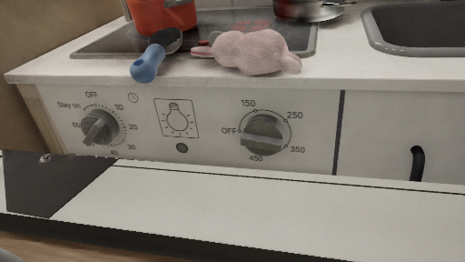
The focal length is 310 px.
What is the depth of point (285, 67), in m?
0.261
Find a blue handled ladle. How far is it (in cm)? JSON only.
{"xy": [163, 40], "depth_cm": 32.9}
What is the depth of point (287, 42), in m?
0.317
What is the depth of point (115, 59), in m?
0.338
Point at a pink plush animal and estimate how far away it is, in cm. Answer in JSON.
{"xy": [260, 56], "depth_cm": 25.3}
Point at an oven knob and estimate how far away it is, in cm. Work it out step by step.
Position in the image: (93, 125)
Edge pixels: (80, 128), (118, 125)
Size in the image = sqrt((118 - 80)**2 + (128 - 125)**2) = 38 px
True size ~ 4.2 cm
Depth = focal length * true size / size in the image = 310 * 4.2 / 38 = 34.3 cm
